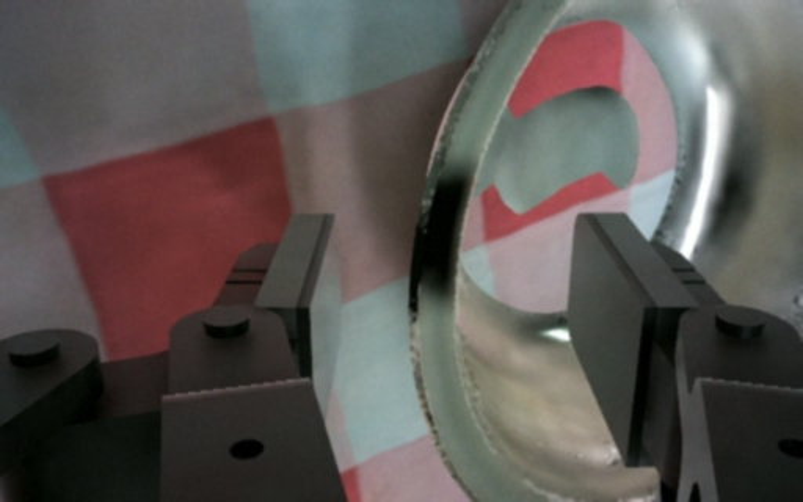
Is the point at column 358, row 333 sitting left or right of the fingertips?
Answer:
left
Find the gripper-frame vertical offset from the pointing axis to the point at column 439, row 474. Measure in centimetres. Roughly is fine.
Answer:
down 7cm
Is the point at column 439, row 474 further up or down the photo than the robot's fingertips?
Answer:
down
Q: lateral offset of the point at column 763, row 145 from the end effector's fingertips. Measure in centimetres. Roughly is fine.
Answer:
right 8cm
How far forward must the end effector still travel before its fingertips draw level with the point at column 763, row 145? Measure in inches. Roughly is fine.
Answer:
3in
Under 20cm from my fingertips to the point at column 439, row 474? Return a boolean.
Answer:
true
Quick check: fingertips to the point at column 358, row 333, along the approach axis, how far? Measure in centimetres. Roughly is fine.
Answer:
3cm
